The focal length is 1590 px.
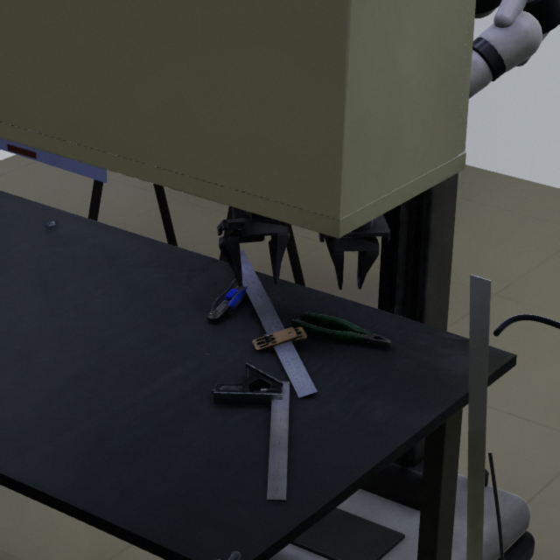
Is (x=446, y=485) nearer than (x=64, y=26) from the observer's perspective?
No

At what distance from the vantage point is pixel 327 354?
7.813ft

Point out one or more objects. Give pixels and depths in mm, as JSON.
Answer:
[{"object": "combination square", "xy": [277, 451], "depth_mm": 2114}, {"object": "blue utility knife", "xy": [223, 311], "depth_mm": 2483}, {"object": "green handled pliers", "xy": [352, 330], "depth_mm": 2430}]

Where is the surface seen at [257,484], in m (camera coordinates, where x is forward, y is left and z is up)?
(2.048, 0.029, -0.263)

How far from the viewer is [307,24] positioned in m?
1.50

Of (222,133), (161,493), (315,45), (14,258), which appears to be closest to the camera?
(315,45)

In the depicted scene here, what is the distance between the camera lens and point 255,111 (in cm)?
157.9

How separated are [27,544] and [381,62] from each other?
6.724 ft

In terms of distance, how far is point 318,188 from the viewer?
1.56 metres

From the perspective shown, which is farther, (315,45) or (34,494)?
(34,494)

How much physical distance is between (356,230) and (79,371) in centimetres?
45.2

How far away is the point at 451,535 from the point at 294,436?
0.42m

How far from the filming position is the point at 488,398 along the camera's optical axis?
3.96 meters

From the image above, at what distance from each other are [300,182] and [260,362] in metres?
0.81

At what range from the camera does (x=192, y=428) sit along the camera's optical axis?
2.17m

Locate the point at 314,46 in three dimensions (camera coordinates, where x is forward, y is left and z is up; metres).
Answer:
(1.509, -0.033, 0.221)

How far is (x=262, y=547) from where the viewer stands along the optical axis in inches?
75.56

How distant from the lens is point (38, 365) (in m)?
2.33
